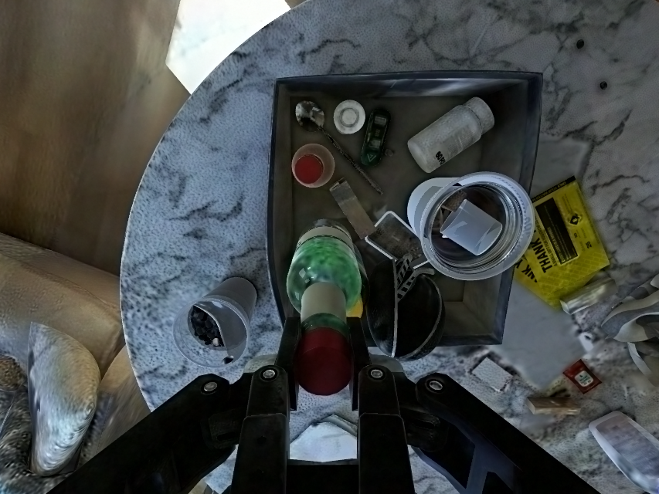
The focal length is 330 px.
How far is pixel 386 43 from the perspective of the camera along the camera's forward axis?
0.42m

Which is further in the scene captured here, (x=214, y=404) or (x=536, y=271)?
(x=536, y=271)

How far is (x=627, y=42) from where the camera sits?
1.388 ft

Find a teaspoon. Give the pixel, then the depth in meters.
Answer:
(311, 123), 0.442 meters

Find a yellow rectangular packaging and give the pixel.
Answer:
(556, 252)

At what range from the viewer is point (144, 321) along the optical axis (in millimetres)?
528

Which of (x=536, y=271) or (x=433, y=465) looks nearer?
(x=433, y=465)

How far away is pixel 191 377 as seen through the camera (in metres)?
0.56

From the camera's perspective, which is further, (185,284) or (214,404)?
(185,284)

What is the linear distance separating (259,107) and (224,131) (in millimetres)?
59

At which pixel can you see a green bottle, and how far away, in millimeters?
(328, 257), 196 millimeters

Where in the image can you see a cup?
(231, 326)

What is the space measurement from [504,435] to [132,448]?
98 mm

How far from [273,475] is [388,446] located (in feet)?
0.09

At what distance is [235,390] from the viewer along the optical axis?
0.11 metres

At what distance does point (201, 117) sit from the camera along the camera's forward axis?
0.44m

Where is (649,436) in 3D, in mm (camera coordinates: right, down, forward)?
(495, 294, 520)

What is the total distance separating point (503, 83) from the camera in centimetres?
37.2

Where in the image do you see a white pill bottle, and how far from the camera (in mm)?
(432, 145), 405 mm

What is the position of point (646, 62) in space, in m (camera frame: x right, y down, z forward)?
(0.405, -0.237, 0.430)

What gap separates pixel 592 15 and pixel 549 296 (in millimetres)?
380

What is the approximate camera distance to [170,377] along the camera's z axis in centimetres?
55.8
